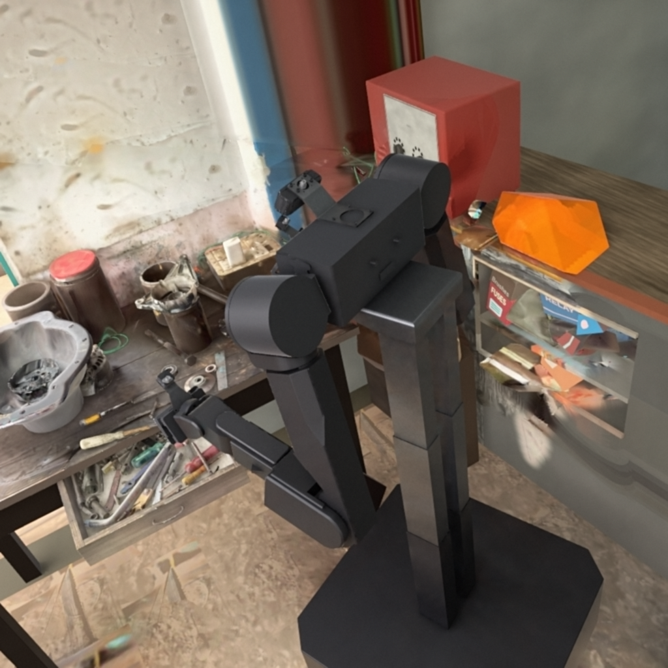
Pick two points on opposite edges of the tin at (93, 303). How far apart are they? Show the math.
Actual span ~ 12.6 cm
Edges: (69, 314), (114, 295)
Span in pixels = sqrt((114 - 69)**2 + (314 - 295)**2) = 49 px
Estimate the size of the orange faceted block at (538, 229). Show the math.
Actual span ~ 28.2 cm
Edges: (492, 221), (607, 241)
Span in pixels = sqrt((607 - 492)**2 + (241 - 221)**2) = 117 px
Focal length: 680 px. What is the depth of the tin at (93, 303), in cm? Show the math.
Distance = focal length * actual span / span in pixels = 680 * 12.6 / 49 = 174.9 cm
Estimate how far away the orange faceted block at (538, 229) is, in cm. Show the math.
Distance = focal length * actual span / span in pixels = 680 * 28.2 / 117 = 163.9 cm
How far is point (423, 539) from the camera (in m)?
1.450
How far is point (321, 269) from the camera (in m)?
1.011
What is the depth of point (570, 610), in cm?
163.5
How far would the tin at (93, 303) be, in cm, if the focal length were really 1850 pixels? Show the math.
Distance = focal length * actual span / span in pixels = 1850 * 12.6 / 49 = 475.7 cm
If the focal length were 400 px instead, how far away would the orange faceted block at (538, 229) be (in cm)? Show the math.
Distance = focal length * actual span / span in pixels = 400 * 28.2 / 117 = 96.4 cm
